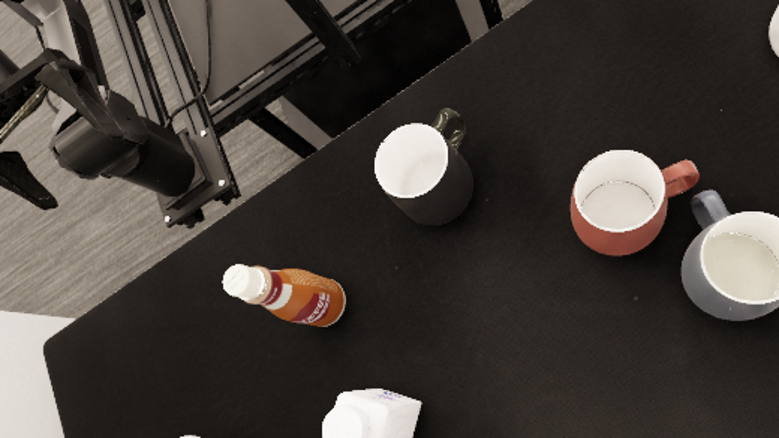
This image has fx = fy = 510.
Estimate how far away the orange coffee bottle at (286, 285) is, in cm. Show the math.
True span: about 5.3 cm
Edge pixels: (276, 316), (292, 268)
Apparent span = sqrt((292 - 276)^2 + (316 - 268)^2) = 51 px
Distance from the camera = focal length * true span / apparent span = 510 * 5.3 / 51 = 53.0 cm
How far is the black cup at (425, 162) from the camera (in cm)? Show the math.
True span: about 11.5 cm
Edge pixels: (410, 124), (450, 221)
Apparent span = sqrt((450 - 410)^2 + (221 - 124)^2) = 105 px
Distance from the camera = focal length * true span / apparent span = 510 * 11.5 / 105 = 55.9 cm
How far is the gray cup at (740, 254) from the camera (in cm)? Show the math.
True span: about 9.9 cm
Edge pixels: (715, 316), (758, 211)
Apparent span = sqrt((758 - 715)^2 + (316 - 211)^2) = 113 px
Distance from the camera = focal length * true span / apparent span = 510 * 9.9 / 113 = 44.7 cm
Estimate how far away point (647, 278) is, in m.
0.524
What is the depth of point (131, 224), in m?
1.757
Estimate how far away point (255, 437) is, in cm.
62.1
